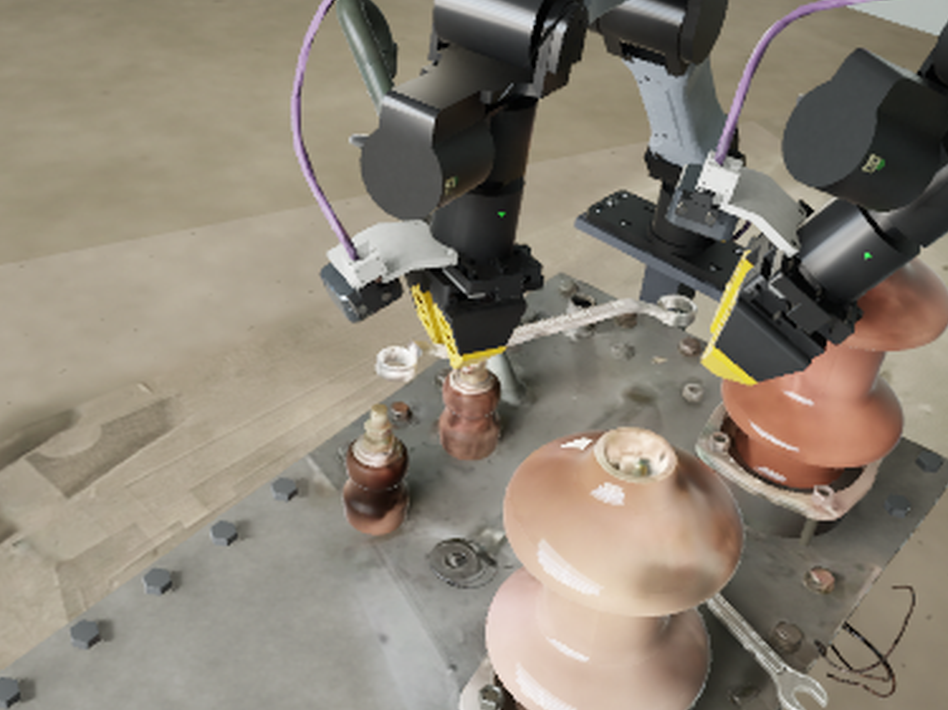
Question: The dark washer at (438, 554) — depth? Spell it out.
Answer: Thirty-five inches

